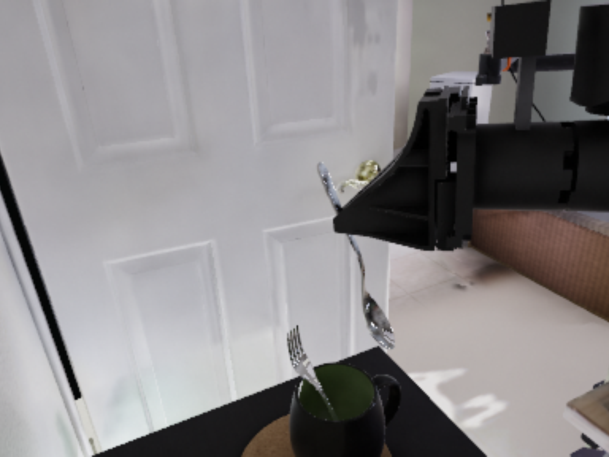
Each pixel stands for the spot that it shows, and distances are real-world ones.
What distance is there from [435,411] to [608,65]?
19.13 inches

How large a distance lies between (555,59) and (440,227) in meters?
0.62

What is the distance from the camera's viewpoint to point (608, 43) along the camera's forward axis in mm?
235

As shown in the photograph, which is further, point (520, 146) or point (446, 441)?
point (446, 441)

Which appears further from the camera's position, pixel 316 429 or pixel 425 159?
pixel 316 429

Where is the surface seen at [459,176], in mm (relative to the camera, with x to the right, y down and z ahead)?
(94, -31, 275)

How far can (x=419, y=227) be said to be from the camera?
1.062ft

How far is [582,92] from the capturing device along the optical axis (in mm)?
255

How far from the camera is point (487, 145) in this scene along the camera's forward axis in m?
0.28

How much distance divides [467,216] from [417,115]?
70 millimetres

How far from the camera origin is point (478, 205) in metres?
0.29

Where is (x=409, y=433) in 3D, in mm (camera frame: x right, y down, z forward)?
(133, 257, 568)

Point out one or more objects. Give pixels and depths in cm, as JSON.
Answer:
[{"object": "silver spoon", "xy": [371, 321], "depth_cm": 39.8}, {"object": "silver fork", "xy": [300, 368], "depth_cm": 50.4}]

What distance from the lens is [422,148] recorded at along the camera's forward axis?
0.30 meters

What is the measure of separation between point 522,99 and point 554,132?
2.7cm

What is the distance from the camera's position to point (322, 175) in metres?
0.34

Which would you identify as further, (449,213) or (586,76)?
(449,213)

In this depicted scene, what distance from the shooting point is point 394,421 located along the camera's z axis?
58.7 centimetres
